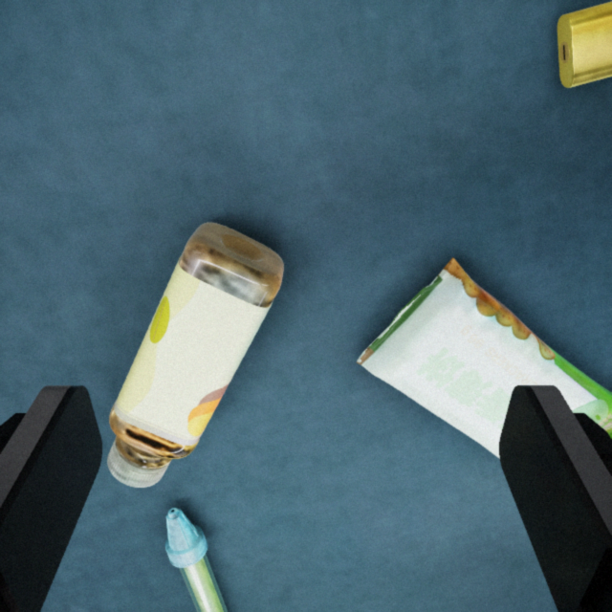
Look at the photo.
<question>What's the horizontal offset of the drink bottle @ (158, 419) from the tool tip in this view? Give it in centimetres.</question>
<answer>Left by 9.0 centimetres</answer>
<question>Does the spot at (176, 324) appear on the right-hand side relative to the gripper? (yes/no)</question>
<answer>No</answer>
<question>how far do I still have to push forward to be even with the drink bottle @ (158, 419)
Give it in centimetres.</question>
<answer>15.5 centimetres</answer>
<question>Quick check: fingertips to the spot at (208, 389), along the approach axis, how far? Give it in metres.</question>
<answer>0.158 metres</answer>
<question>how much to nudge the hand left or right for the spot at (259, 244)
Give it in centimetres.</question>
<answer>Left by 2.8 centimetres</answer>
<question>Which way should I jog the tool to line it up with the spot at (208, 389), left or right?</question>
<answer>Left</answer>
